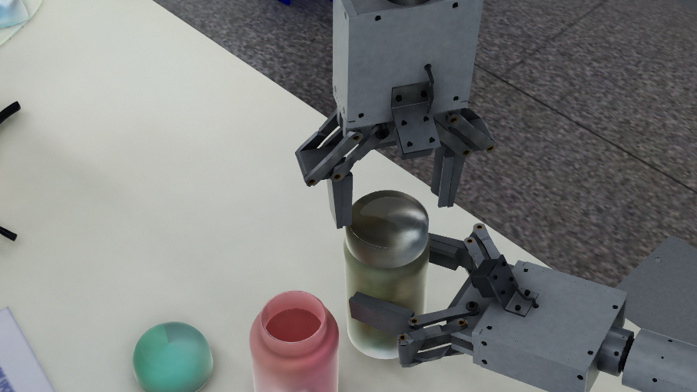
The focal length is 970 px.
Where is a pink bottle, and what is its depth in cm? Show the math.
Position in the image: (284, 328)
Edge pixels: (251, 361), (338, 361)
Size in the image = 338 - 251 = 87 px
True size ≈ 7.5 cm
Distance from the camera = focal length * true size / size in the image = 970 * 7.5 / 87 = 83.6 cm
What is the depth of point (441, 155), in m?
0.76
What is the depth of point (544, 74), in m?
2.39
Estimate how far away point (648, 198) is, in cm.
212.9
